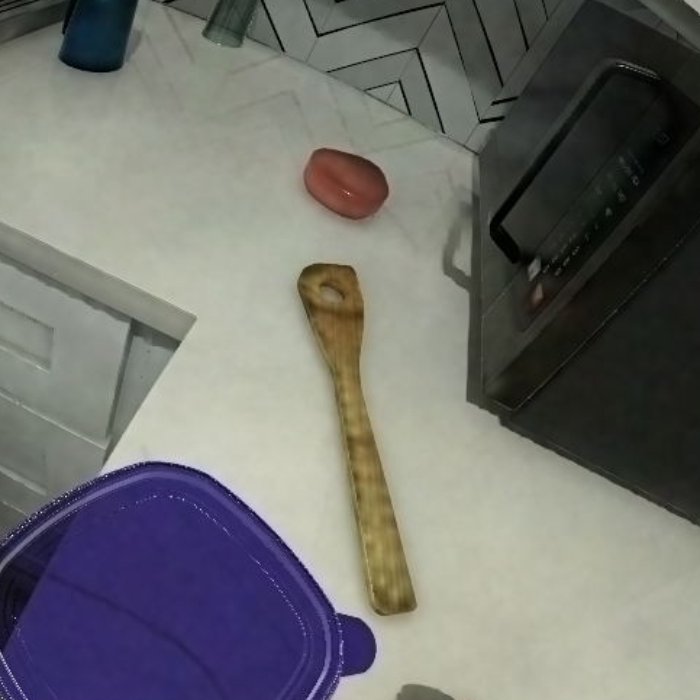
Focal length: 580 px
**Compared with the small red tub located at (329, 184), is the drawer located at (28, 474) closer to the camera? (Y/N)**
N

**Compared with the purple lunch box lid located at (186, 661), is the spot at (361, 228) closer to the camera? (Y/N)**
N

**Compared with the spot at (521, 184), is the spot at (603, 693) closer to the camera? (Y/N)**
Y

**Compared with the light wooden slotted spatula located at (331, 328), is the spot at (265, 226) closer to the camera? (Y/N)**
N

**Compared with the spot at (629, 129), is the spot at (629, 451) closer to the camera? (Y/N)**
N

